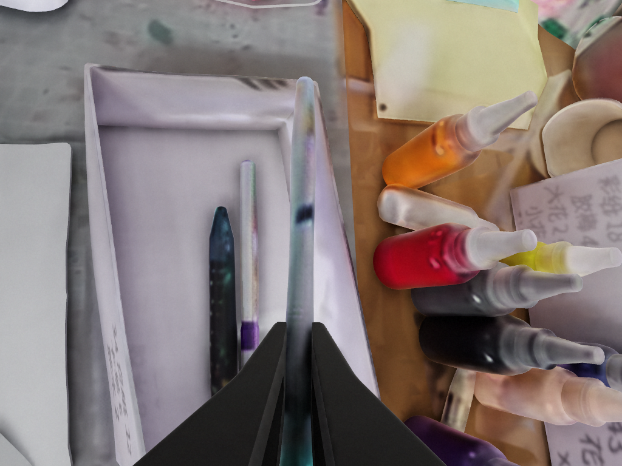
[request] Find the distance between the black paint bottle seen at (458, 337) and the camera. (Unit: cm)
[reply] 23.1 cm from the camera.
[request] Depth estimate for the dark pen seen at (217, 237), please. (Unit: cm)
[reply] 21.0 cm, roughly.
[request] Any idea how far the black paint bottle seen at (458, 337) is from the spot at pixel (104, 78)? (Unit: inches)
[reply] The distance is about 8.7 in.
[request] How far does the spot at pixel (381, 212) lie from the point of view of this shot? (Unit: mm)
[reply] That's 265 mm.
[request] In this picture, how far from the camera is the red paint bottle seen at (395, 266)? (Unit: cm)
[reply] Around 24.0 cm.
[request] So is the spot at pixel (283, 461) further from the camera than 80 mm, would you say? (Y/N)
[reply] Y
